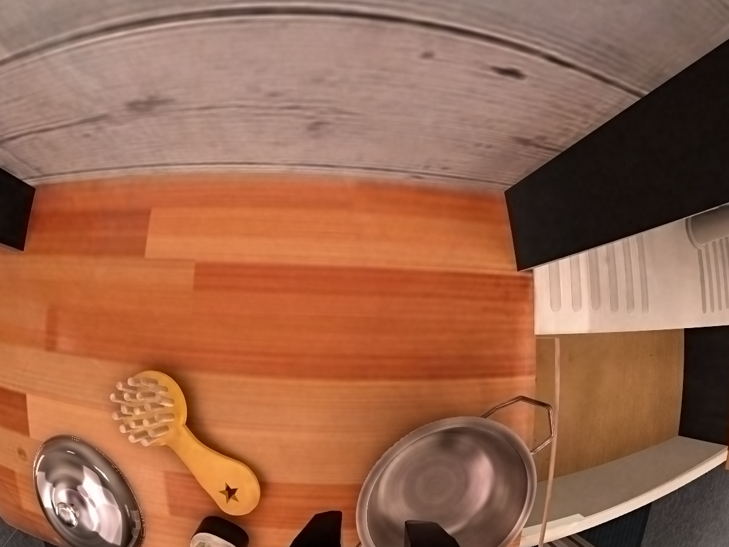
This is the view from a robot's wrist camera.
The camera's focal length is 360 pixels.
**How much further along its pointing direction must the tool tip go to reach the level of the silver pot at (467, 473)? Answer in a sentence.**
That'd be 57 mm.

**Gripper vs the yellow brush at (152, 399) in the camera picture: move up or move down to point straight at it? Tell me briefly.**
Up, in its own frame.

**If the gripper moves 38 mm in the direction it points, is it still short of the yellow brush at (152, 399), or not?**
no

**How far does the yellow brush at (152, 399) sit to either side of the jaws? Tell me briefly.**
Should be 112 mm to the left.

